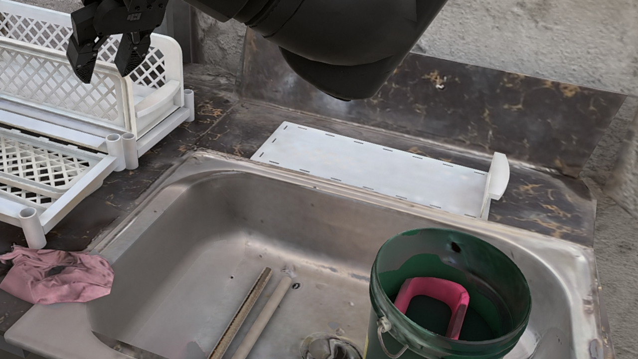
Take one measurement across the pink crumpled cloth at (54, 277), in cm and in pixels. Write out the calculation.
Real size ≈ 11.7 cm
Endpoints: (6, 274), (112, 281)
Apparent size = √((112 - 6)² + (281 - 274)²) = 106 px
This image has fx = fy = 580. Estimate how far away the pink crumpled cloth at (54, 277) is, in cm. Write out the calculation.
Distance = focal length × real size / apparent size = 580 × 11.7 / 106 = 64.0 cm
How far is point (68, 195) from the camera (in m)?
0.750
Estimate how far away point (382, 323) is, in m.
0.583
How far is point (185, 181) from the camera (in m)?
0.855
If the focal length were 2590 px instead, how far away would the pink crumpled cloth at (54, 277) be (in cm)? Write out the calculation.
Distance = focal length × real size / apparent size = 2590 × 11.7 / 106 = 285.9 cm
